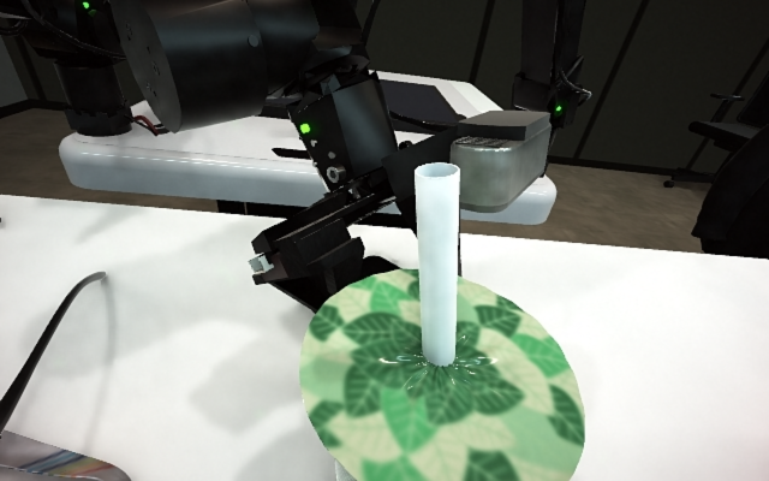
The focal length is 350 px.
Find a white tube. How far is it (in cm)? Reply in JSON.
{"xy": [439, 219], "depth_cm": 9.0}
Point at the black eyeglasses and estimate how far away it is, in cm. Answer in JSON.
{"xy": [13, 390], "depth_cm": 14.3}
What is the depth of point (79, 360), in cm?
20.3
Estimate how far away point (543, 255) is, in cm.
35.5
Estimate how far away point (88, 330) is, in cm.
22.0
